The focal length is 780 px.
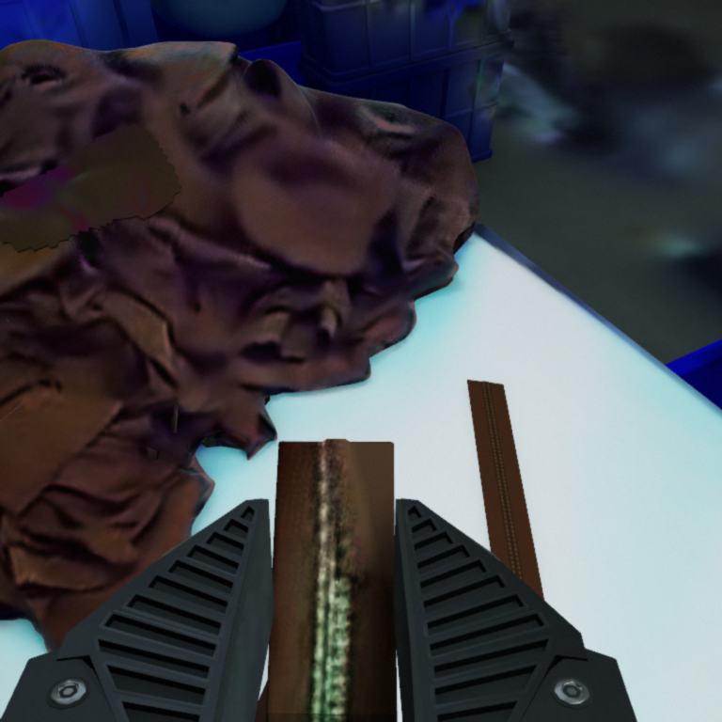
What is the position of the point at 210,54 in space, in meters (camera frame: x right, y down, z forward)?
(-0.121, -0.246, 0.624)

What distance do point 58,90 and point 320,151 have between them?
208 mm

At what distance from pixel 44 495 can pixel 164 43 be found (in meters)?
0.390

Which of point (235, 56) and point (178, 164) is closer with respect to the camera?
point (178, 164)

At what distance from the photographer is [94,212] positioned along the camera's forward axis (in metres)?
0.525

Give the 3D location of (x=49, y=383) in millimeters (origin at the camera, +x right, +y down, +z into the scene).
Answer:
(-188, 13, 470)

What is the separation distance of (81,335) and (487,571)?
1.287 ft

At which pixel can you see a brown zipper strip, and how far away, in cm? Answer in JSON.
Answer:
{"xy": [513, 514], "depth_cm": 46.5}

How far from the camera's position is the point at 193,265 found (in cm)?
51.0

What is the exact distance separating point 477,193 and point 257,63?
0.225m

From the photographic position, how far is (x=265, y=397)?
540mm

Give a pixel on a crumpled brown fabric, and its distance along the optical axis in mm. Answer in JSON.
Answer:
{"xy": [51, 212], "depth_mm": 548}

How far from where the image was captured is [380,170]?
0.654 metres

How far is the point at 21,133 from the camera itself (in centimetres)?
62.1

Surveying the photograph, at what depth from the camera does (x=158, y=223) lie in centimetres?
51.6

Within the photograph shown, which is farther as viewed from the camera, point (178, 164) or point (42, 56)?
point (42, 56)

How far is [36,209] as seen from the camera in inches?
21.90

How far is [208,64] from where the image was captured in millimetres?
618
